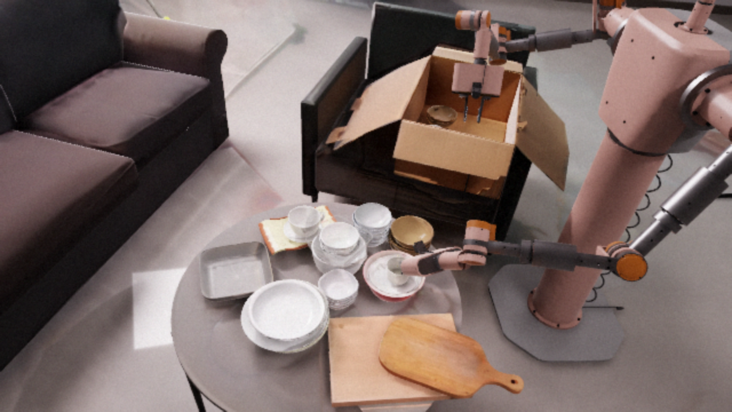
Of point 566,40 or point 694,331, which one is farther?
point 694,331

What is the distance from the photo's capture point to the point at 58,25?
6.810ft

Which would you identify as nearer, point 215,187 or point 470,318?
point 470,318

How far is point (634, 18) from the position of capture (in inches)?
51.80

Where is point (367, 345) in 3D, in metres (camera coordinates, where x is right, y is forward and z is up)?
(0.004, 1.258, -0.356)

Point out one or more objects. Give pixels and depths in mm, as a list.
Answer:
- small white bowl (342, 239): 1446 mm
- gray rectangular dish (247, 259): 1483 mm
- rectangular wooden cutting board (347, 350): 1240 mm

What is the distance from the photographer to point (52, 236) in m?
1.56

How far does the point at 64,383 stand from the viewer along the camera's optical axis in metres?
1.61

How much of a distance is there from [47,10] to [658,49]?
7.356 ft

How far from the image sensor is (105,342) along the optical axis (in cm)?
173.2

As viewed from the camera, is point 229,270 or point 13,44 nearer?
point 229,270

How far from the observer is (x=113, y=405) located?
156.3cm

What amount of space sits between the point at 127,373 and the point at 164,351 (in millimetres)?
129

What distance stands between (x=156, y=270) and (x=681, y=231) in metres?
2.45

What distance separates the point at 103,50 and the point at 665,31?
2.28 metres

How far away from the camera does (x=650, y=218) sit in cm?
248.4

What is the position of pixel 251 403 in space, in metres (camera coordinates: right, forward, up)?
(-0.268, 1.144, -0.460)

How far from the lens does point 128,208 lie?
6.756 feet
